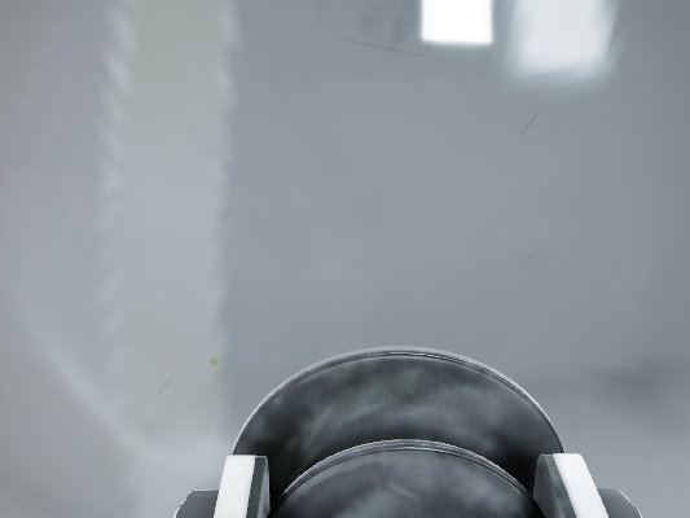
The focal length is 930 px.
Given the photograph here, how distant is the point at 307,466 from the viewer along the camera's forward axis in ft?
0.511

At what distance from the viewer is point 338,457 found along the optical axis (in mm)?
140

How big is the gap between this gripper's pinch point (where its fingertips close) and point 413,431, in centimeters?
1.4

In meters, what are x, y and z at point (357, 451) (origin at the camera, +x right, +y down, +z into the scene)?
(0.002, 0.029, 0.140)

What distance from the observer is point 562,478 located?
14.4 centimetres

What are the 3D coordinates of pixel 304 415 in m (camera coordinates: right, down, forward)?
(-0.007, 0.026, 0.155)

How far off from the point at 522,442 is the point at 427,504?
0.090ft

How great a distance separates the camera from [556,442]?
15.9 centimetres

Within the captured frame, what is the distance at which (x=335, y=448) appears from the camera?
0.154 m

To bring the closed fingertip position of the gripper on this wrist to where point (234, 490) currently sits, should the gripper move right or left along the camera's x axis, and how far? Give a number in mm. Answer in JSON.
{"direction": "left", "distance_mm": 26}

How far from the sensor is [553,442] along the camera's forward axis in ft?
0.521

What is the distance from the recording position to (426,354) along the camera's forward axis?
15.3 centimetres

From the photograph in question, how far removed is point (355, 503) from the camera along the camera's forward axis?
0.452 ft

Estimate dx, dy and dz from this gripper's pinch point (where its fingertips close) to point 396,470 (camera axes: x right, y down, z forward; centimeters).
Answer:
(-0.2, -0.8, -2.2)

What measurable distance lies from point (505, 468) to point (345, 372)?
3.2cm

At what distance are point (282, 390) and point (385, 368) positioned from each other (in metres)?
0.017

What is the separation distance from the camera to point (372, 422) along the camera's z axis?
0.503 ft

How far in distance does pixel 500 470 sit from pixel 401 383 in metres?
0.022

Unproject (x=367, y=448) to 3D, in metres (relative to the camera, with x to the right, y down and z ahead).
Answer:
(0.003, 0.028, 0.140)

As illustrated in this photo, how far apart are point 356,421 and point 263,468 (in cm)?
1.7

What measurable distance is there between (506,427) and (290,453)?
37 millimetres
